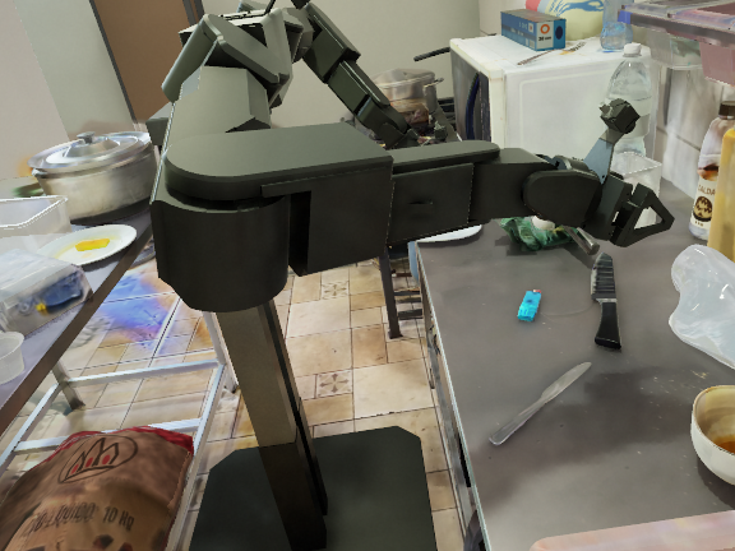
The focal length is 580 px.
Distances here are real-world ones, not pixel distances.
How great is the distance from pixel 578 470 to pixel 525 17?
1179mm

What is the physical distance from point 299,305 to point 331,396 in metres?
0.734

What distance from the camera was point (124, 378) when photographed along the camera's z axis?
234.1cm

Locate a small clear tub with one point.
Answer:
(4, 365)

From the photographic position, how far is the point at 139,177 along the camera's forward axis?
1746 millimetres

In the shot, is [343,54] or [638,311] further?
[343,54]

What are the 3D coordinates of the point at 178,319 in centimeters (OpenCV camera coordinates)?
(-93.1, 21.8, 292.6)

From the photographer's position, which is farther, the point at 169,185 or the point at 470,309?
the point at 470,309

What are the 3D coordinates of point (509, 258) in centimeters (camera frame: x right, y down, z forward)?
(27.8, -3.3, 110.4)

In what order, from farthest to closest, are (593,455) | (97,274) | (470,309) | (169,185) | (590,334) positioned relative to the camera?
1. (97,274)
2. (470,309)
3. (590,334)
4. (593,455)
5. (169,185)

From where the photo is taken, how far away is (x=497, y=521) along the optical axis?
0.609 m

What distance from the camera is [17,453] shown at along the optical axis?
6.735ft

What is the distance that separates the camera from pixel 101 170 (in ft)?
5.445

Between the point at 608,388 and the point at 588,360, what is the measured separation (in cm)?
6.3

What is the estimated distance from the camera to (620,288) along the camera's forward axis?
3.136ft

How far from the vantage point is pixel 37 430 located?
91.97 inches

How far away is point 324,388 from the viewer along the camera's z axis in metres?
2.288

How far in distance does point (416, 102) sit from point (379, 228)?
6.889ft
